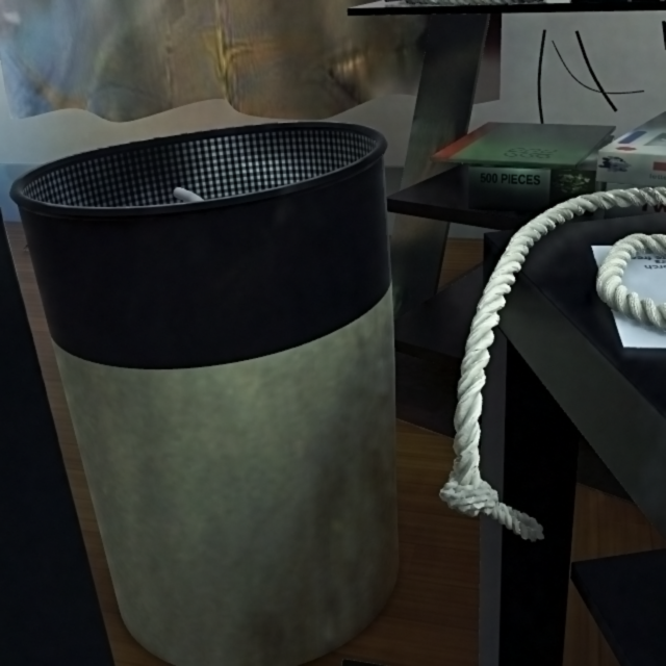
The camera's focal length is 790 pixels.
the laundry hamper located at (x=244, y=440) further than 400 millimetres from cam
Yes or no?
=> Yes.
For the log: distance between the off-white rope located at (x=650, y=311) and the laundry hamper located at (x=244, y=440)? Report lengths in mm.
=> Approx. 377 millimetres.
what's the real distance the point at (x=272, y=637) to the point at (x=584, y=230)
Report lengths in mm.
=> Approx. 483 millimetres.
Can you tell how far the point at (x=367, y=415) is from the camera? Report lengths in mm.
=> Approx. 714 millimetres.
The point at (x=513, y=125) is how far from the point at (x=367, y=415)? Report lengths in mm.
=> Approx. 686 millimetres.
